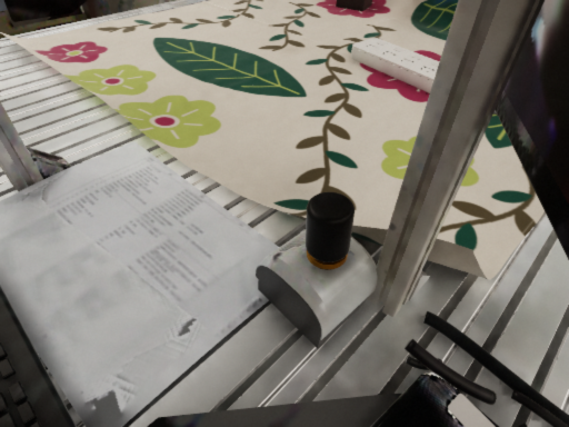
**Question:** Given the spot at (512, 165) and the spot at (119, 81), return the one farther from the camera.
**Answer:** The spot at (119, 81).

**Question:** What distance separates the spot at (483, 20) from the white power strip at (415, 72)? Roughly is fine. Write numbers in words.
**Answer:** Fifty centimetres.

**Question:** How far into the scene is the spot at (421, 31), counting from the camera? Roughly is fine. Write numbers in words.
**Answer:** Eighty-five centimetres.

**Question:** What's the distance from my viewpoint to the white power strip at (415, 72)? Roughly is fine. Write numbers in words.
**Answer:** Sixty-two centimetres.

**Question:** how far away is the spot at (483, 20) from the camera in this shot
Roughly is fine. Write numbers in words.
**Answer:** Seventeen centimetres.

**Question:** How far do you reckon the spot at (119, 81) is from the spot at (319, 135)? Roughly is fine. Write numbers in words.
**Answer:** Thirty-seven centimetres.

**Question:** Give the depth of the spot at (66, 371) relative to the camera. Roughly is fine. Write numbers in words.
**Answer:** Twenty-eight centimetres.

**Question:** Does the spot at (400, 102) sit beyond the 36 centimetres mark from the camera? (yes/no)
**Answer:** Yes.

